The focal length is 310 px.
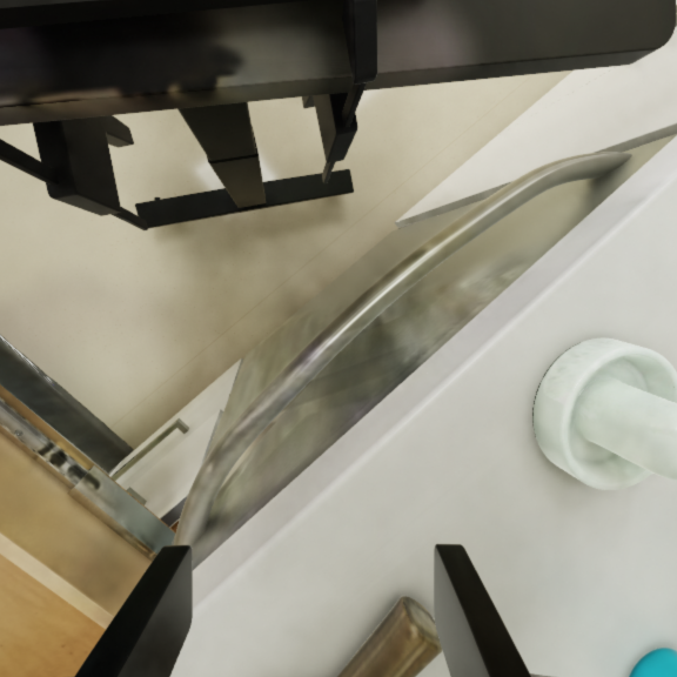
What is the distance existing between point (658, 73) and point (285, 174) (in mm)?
832

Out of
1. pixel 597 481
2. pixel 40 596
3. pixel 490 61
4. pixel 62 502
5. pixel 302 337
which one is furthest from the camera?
pixel 302 337

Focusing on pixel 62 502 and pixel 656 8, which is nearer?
pixel 656 8

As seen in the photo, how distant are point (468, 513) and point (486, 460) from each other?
0.130ft

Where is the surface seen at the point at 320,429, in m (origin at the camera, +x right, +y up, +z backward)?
(-0.017, -0.076, -0.293)

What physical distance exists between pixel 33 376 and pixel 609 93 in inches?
59.07

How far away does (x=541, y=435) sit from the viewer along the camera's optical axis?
0.23 m

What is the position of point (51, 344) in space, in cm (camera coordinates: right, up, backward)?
(-85.8, -0.7, -92.5)

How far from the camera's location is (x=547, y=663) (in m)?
0.29

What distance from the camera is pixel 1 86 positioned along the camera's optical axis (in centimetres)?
13.8

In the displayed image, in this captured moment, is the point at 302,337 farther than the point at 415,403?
Yes

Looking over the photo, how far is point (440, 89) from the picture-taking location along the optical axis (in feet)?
3.14

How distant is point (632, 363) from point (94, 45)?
15.18 inches

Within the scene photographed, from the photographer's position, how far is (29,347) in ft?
3.00

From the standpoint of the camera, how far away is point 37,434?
0.32 metres

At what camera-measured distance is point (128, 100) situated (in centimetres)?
15.3

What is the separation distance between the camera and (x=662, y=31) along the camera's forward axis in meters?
0.20
